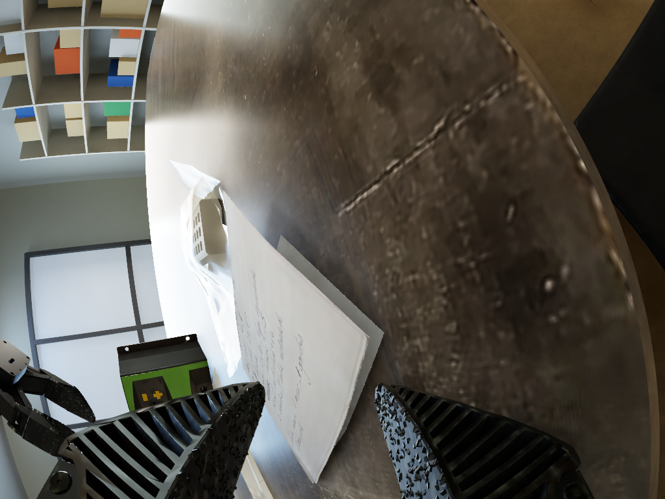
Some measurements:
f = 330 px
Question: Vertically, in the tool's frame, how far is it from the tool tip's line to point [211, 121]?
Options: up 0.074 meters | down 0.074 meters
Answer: up 0.074 meters

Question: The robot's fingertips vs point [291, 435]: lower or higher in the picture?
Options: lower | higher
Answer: higher

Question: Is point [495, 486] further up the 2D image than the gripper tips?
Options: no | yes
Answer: no

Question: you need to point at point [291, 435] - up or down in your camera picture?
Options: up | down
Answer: down

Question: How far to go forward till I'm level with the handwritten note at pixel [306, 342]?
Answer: 0.033 meters

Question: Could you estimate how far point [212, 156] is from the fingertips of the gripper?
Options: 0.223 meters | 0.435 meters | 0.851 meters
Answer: 0.223 meters

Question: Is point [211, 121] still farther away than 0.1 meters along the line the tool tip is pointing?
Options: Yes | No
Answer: Yes

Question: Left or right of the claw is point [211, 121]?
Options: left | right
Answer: left

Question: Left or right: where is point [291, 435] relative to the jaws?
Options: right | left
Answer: left

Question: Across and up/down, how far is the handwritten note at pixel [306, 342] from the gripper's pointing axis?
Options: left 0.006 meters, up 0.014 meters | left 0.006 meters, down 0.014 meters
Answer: left 0.006 meters, down 0.014 meters

